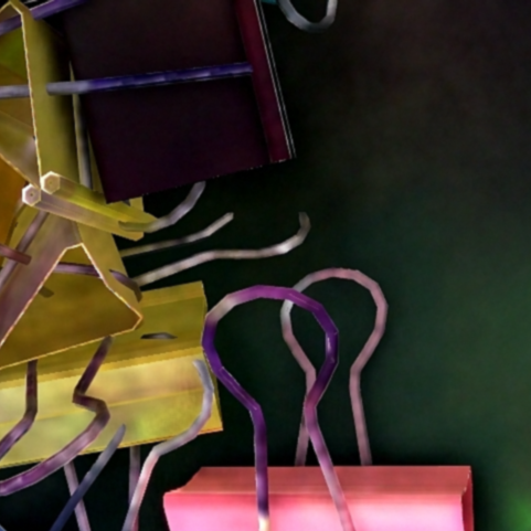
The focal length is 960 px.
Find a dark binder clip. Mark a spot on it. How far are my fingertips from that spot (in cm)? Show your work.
Where the fingertips would meet: pixel (226, 425), depth ≈ 7.9 cm
Dark binder clip: pixel (161, 88), depth ≈ 13.0 cm
Forward = object depth − fingertip depth = 13.0 − 7.9 = 5.1 cm
Right of the fingertips ≈ -0.7 cm
Down from the fingertips ≈ -4.0 cm
Distance = √(forward² + right² + down²) = √(5.1² + (-0.7)² + (-4.0)²) = 6.5 cm
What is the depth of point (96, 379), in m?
0.143
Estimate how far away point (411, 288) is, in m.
0.156
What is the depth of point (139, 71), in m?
0.130
